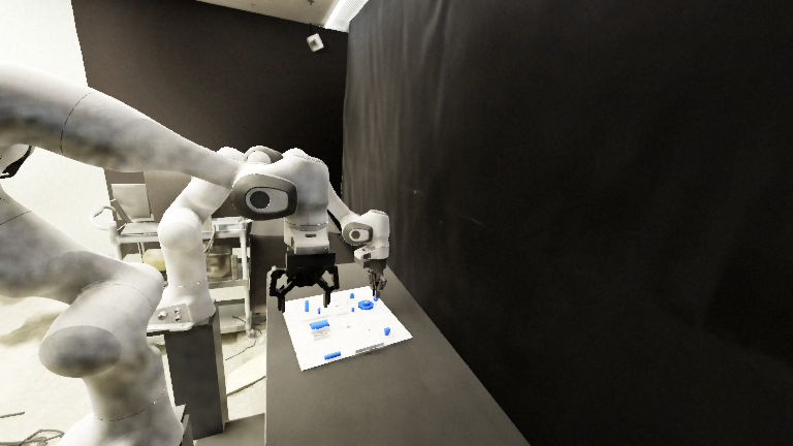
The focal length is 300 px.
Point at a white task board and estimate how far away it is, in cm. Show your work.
Pixel: (350, 328)
Edges: (291, 337), (387, 308)
Apparent span = sqrt((387 - 291)^2 + (337 - 308)^2) = 100 px
Actual span: about 38.1 cm
Distance = focal length * actual span / apparent span = 300 * 38.1 / 100 = 114.3 cm
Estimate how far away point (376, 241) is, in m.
1.12
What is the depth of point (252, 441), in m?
1.17
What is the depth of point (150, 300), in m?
0.56
